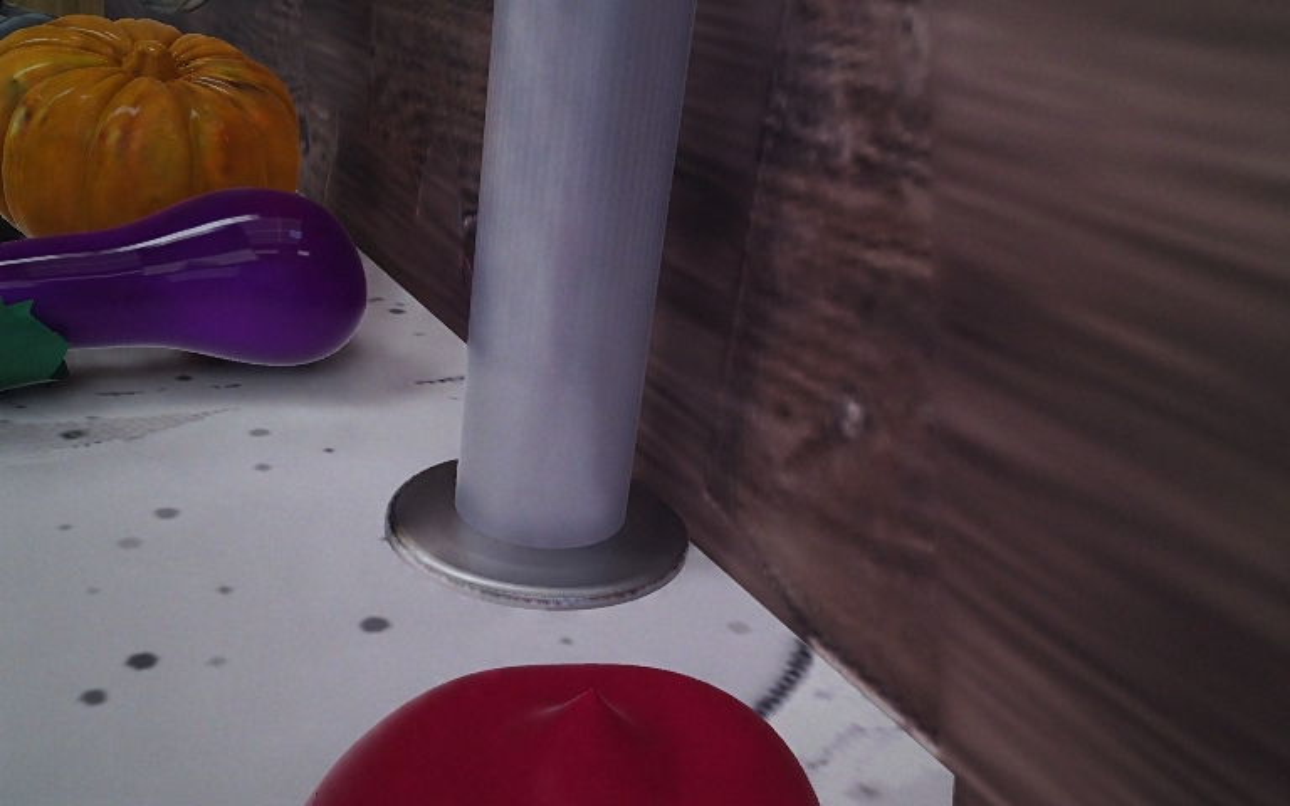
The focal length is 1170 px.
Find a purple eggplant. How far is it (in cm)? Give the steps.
Position in the image: (252, 266)
Endpoints: (172, 204), (184, 350)
Size in the image = √((184 − 172)² + (350 − 204)²) = 146 px
Real size ≈ 2.5 cm
Depth = focal length × real size / size in the image = 1170 × 2.5 / 146 = 20.0 cm
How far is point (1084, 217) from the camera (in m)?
0.115
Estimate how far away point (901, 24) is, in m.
0.134
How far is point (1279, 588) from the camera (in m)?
0.101
